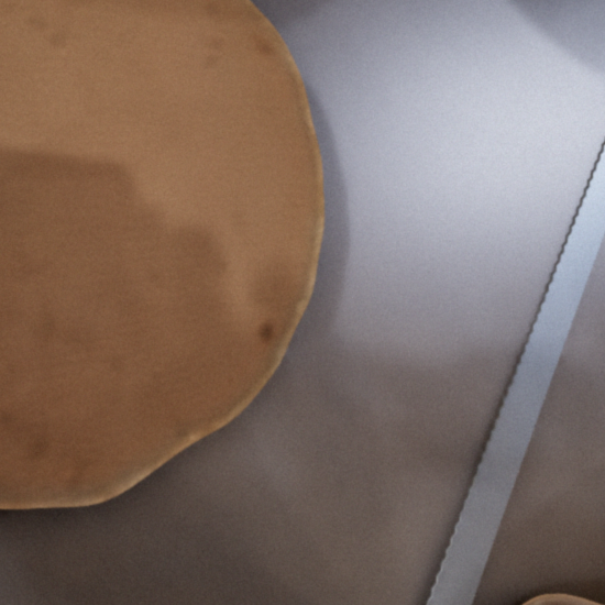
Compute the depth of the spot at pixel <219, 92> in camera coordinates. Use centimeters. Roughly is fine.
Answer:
~22 cm
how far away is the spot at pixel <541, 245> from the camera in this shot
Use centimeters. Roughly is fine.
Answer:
~33 cm
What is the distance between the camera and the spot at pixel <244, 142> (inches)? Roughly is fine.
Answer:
~9 in
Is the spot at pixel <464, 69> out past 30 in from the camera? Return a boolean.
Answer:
false
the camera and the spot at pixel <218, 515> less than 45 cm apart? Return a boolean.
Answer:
true
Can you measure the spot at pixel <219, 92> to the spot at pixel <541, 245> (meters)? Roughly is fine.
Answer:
~0.17 m
